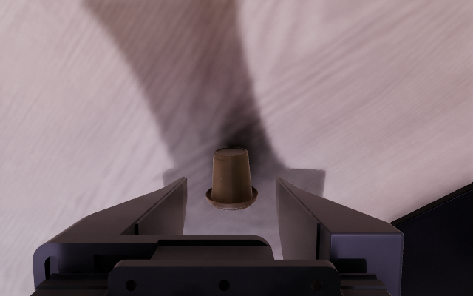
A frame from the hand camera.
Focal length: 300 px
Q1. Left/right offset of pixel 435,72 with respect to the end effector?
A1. The lateral move that lines the hand up with pixel 435,72 is 10.8 cm to the right.

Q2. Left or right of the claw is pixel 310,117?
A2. To bring the tool in line with pixel 310,117, nudge it right.

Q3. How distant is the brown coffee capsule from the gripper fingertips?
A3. The gap between the jaw tips and the brown coffee capsule is about 0.9 cm.

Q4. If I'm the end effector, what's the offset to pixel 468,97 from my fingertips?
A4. The end effector reaches pixel 468,97 with its fingertips after moving 13.0 cm to the right, 4.8 cm up and 1.1 cm forward.

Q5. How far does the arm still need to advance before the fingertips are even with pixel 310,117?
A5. The forward distance from the fingertips along the gripper's pointing direction to pixel 310,117 is 1.7 cm.

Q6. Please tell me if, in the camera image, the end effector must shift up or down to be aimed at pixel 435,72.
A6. To point right at pixel 435,72, the image-frame shift for the gripper is up.

